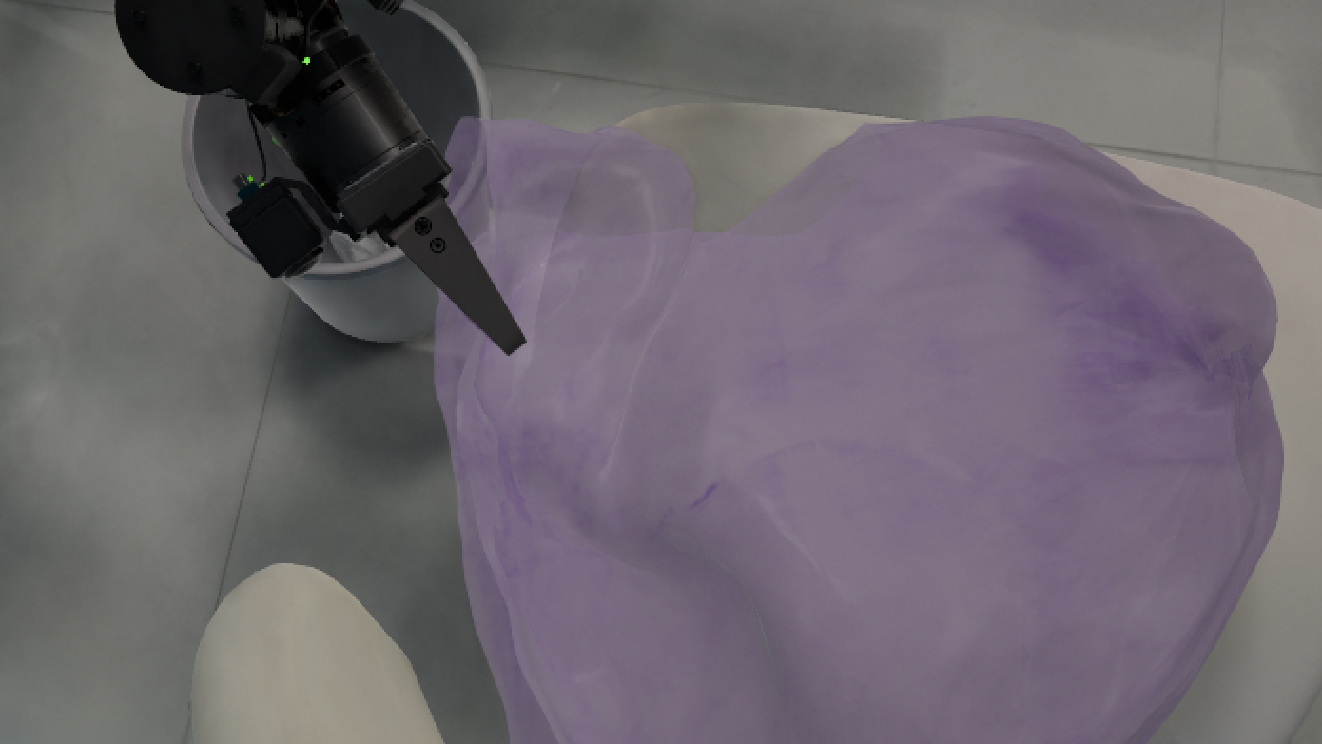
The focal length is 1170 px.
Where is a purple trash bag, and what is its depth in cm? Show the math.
Position in the image: (1050, 478)
Edge pixels: (462, 539), (1270, 539)
Size in pixels = 1270 - 462 = 808 px
True size ≈ 33.1 cm
Depth = focal length * true size / size in pixels = 1170 * 33.1 / 808 = 47.9 cm
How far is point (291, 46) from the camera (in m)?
0.48
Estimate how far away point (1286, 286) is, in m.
0.56
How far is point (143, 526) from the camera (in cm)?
103.2
